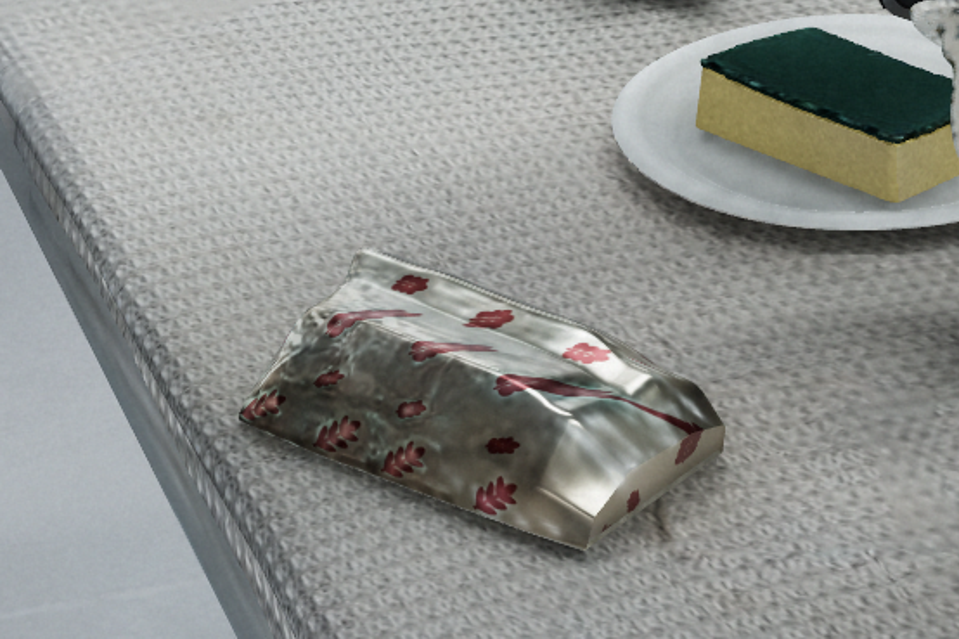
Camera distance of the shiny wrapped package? Around 1.21 m
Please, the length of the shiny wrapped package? Around 0.14 m
